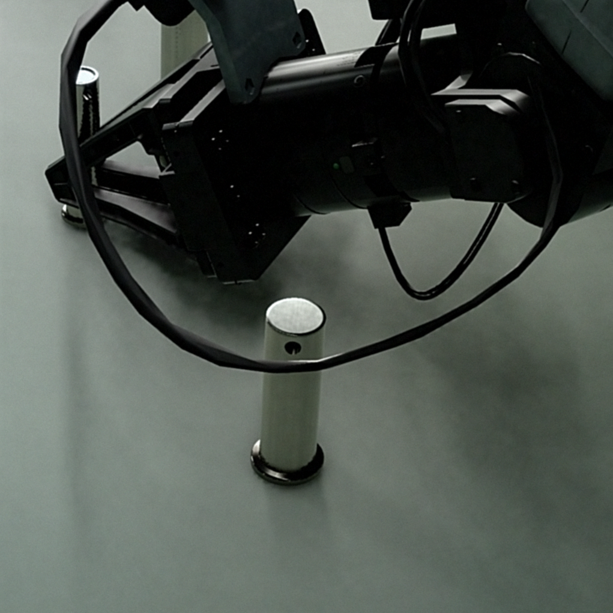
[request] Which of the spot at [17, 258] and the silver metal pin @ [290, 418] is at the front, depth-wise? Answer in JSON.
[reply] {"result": "silver metal pin @ [290, 418]"}
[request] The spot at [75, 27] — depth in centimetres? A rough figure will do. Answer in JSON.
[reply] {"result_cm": 72}
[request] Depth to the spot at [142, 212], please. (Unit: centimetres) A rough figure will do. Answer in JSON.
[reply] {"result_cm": 82}
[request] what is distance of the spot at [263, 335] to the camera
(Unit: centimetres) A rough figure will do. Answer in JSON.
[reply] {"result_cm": 80}
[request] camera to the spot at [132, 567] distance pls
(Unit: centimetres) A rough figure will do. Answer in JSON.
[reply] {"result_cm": 70}
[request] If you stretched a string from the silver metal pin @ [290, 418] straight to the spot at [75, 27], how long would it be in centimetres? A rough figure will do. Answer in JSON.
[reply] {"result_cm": 15}
